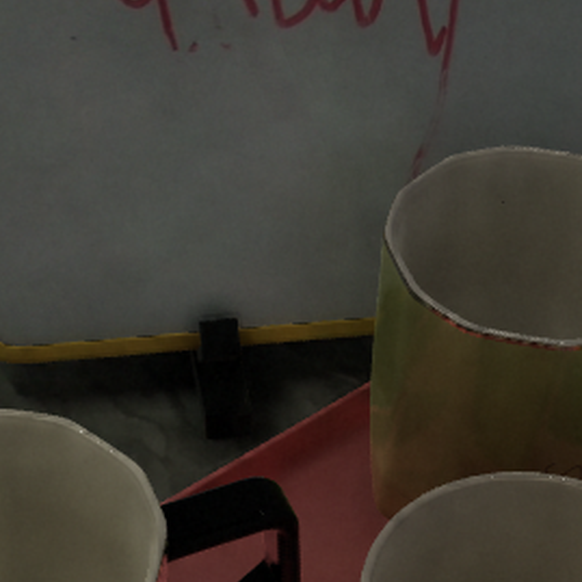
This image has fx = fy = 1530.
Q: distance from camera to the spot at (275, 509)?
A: 36.6 cm
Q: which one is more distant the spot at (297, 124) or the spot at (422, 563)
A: the spot at (297, 124)
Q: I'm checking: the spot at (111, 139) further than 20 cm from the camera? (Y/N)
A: Y
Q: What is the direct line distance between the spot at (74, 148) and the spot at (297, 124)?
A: 7.5 cm
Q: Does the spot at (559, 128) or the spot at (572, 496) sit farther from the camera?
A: the spot at (559, 128)
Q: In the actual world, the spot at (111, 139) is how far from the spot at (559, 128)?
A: 15.1 cm
